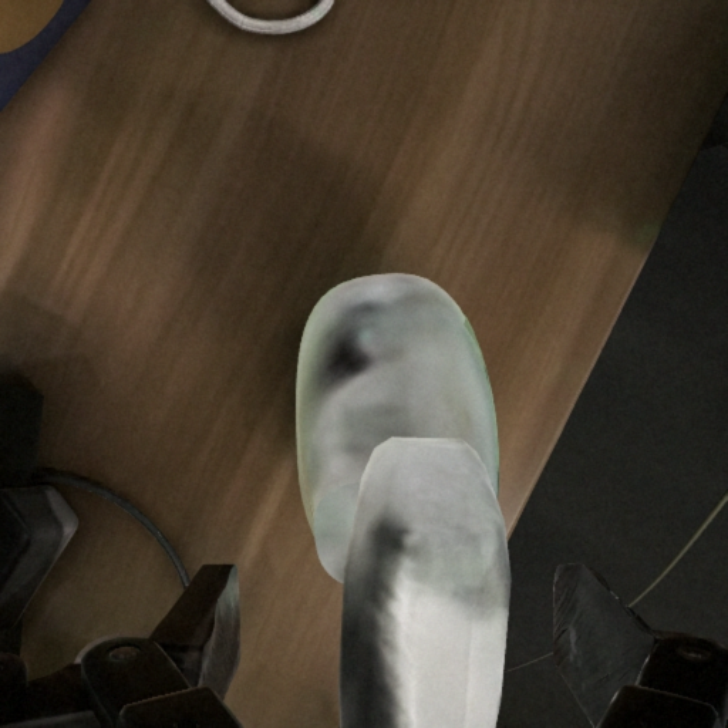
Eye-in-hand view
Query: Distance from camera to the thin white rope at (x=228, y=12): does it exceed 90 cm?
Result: no
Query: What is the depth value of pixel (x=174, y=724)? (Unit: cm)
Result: Close to 9.0 cm.
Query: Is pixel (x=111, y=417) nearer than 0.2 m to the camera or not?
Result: no
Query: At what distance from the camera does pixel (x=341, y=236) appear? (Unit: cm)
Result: 38.5 cm or so.
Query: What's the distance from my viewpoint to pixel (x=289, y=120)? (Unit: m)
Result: It's 0.378 m away.
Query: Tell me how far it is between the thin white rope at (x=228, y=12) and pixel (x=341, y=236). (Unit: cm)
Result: They're about 11.7 cm apart.
